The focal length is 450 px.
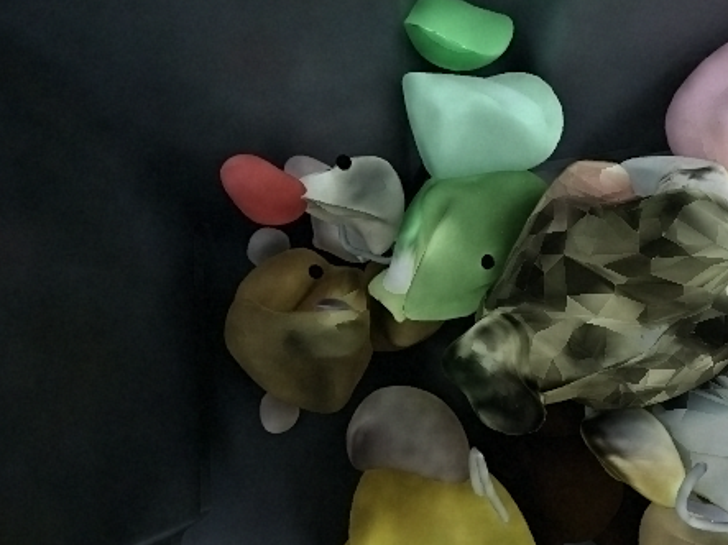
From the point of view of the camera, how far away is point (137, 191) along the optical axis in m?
0.13

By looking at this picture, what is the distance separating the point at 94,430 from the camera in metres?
0.10

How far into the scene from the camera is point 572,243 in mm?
81

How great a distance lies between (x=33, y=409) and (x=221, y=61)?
0.08 m

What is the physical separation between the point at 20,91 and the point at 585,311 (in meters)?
0.12

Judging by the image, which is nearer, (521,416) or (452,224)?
(521,416)

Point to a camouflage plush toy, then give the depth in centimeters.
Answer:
(584, 293), 7.8 centimeters

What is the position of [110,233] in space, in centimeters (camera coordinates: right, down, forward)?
(-6.3, -0.9, 11.9)

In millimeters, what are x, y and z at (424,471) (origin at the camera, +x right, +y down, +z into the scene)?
(13, 42, 93)

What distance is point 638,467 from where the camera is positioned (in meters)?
0.07

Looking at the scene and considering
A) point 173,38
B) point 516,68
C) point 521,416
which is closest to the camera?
point 521,416

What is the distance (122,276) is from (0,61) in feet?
0.16

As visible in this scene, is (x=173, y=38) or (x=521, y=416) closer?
(x=521, y=416)

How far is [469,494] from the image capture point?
9.0 centimetres

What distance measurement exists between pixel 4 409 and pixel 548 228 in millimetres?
103

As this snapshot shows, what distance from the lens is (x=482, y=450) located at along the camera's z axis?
13.0cm

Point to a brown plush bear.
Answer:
(285, 327)

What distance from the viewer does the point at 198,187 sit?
144 millimetres

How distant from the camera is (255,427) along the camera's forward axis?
0.14 m
